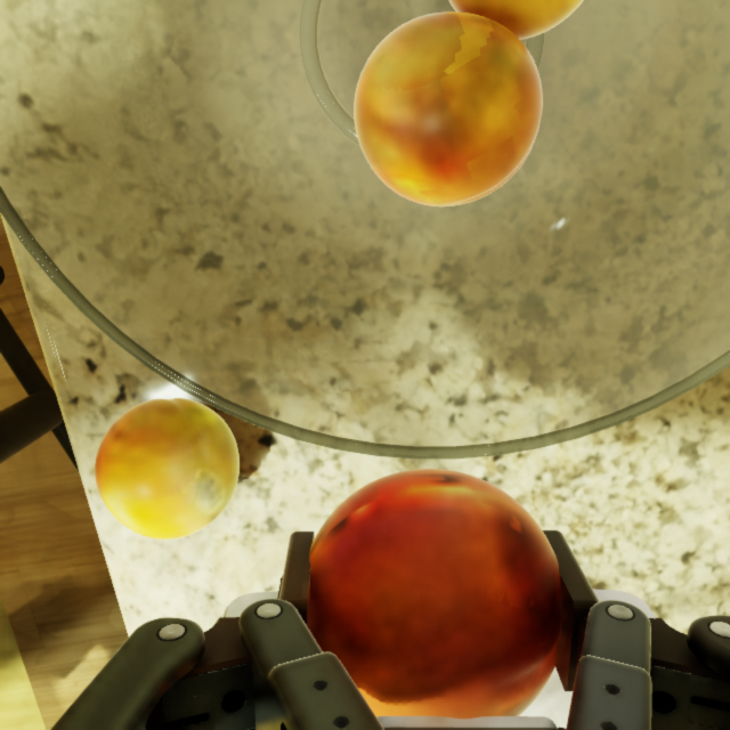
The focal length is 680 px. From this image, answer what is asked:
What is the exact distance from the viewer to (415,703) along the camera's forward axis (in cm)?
14.1

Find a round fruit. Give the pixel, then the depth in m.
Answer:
(163, 467), 0.271 m

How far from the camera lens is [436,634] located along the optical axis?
0.138 m

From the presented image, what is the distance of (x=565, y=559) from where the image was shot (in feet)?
0.535

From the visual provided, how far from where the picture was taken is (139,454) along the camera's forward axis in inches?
10.70

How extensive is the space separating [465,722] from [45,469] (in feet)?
4.510

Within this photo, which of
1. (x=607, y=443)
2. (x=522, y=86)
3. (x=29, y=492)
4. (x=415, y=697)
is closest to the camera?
(x=415, y=697)

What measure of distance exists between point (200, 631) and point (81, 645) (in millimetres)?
1489

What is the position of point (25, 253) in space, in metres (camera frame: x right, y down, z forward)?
(-0.156, -0.051, 0.311)

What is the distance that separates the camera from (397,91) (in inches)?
8.52

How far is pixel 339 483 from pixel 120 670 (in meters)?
0.215

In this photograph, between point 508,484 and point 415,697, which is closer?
point 415,697

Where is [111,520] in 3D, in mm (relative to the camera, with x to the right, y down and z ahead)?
(-128, 78, 340)

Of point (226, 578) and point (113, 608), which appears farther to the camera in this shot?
point (113, 608)

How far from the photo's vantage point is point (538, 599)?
146mm

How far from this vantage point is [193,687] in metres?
0.127

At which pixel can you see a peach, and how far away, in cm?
[470, 100], 21.2 cm

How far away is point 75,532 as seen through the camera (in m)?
1.347

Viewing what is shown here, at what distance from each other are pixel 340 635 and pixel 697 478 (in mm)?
245
